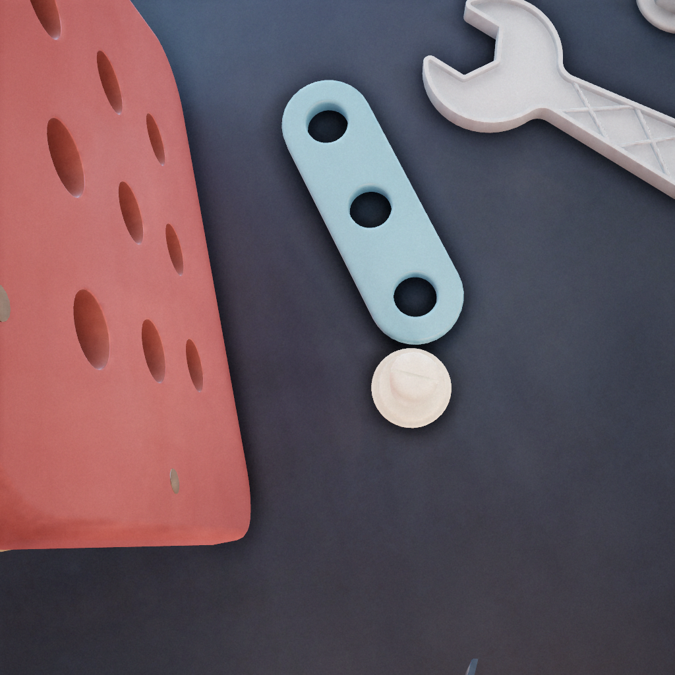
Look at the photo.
### The light blue plastic strip near x=382, y=262 is how far from the camera in mm? Digits only.
243

### Is the white plastic bolt near x=401, y=382 more remote from the camera than the point at x=476, y=455? True or false?
False.

### Say how far the point at x=561, y=481 is from the white plastic wrench near x=489, y=94. Report lengths in mm. Digits only.
136

### What's the spatial distance between the light blue plastic strip near x=382, y=262 and the white plastic bolt near x=401, y=382 in mm? Digits only.
62

### Give the depth of the white plastic wrench near x=489, y=94 relative to the camera. Report lengths in mm. Digits only.
250

### Is the point at x=561, y=481 in excess of 300 mm from the lens? True or false?
False.

### Which one is more in the foreground, the point at x=58, y=202 or the point at x=637, y=152?
point at x=58, y=202

### Guess how far the point at x=428, y=88 is from the lens. Report lengths in mm. Digits only.
253

